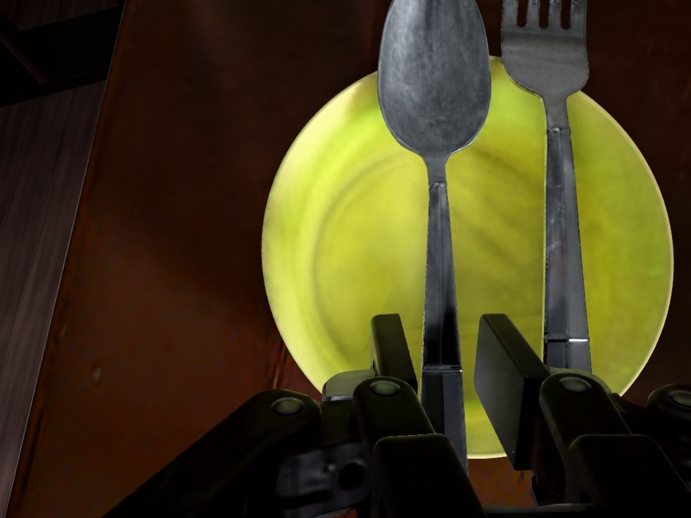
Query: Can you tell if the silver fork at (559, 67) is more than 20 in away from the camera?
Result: No.
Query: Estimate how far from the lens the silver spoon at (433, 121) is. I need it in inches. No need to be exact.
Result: ~8 in.
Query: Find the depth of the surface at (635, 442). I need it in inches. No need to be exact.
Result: ~4 in.
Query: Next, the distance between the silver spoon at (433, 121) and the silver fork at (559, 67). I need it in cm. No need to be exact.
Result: ~4 cm.
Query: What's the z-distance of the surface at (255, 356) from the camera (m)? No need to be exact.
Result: ~0.24 m.
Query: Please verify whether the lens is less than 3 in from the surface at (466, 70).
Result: No.
